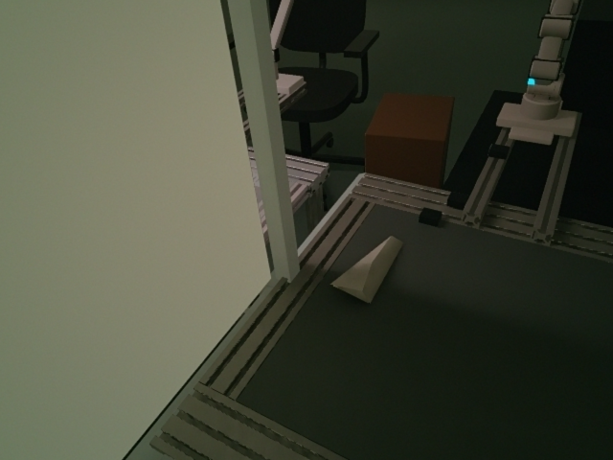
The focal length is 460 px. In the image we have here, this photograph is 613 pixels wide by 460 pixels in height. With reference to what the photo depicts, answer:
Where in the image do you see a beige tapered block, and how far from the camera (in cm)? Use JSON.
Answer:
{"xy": [364, 288], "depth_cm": 65.6}

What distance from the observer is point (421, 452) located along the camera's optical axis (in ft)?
1.65

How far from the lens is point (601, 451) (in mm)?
487

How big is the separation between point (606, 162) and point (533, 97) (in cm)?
33.0

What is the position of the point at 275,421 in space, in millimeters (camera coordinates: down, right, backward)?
(226, -37, -543)

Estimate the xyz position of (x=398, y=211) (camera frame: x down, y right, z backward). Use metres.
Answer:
(-0.034, 0.168, -0.832)

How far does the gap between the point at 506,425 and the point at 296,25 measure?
200.6 cm

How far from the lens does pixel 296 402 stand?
0.56 meters

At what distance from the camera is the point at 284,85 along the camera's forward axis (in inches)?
46.40

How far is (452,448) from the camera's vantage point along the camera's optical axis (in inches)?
19.76

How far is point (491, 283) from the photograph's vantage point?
2.236ft

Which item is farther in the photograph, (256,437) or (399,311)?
(399,311)

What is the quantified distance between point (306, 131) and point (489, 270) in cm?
160.2

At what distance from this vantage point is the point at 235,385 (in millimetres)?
594

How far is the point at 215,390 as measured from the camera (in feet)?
1.91

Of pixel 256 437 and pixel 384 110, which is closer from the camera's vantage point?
pixel 256 437

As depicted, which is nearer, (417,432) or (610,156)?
(417,432)

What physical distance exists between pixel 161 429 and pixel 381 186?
57.3cm
